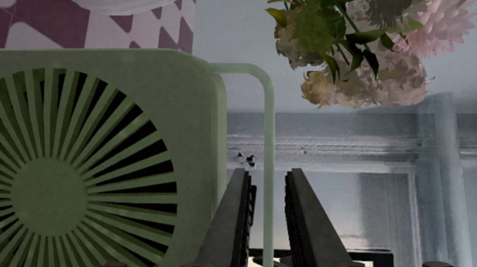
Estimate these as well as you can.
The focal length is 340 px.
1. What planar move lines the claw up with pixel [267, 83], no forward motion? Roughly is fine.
Left: 0 cm, up: 5 cm
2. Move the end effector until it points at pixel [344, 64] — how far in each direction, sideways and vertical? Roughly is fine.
Right: 8 cm, up: 5 cm
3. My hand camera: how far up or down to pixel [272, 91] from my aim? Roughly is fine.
Up: 4 cm
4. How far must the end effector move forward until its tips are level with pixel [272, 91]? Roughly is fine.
1 cm
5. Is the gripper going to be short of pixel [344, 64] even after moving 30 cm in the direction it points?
No
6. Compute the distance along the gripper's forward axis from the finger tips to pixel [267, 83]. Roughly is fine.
1 cm
